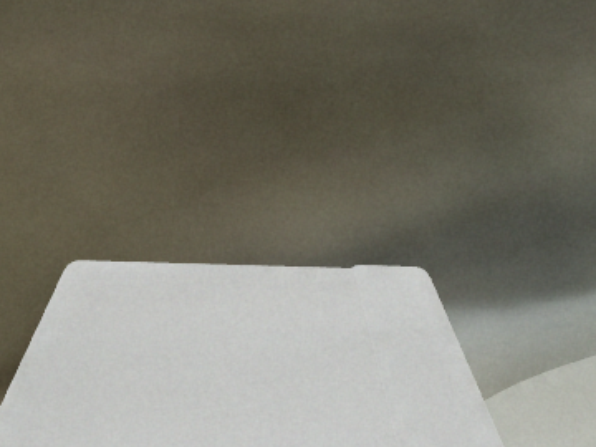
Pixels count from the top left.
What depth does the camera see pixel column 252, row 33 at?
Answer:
22.0 centimeters
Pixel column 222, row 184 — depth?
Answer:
23.5 centimeters
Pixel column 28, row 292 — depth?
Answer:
24.1 centimeters
